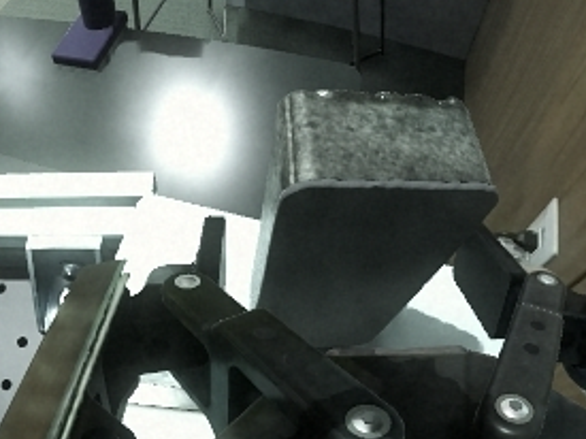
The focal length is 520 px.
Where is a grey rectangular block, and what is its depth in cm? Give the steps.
Position in the image: (329, 263)
Edge pixels: (264, 203), (470, 235)
Size in the image = √((470 − 264)² + (235 − 203)²) = 208 px
True size ≈ 5.4 cm
Distance = focal length × true size ÷ size in the image = 520 × 5.4 ÷ 208 = 13.5 cm
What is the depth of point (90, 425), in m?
0.075
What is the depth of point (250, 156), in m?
0.337
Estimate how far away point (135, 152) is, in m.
0.339
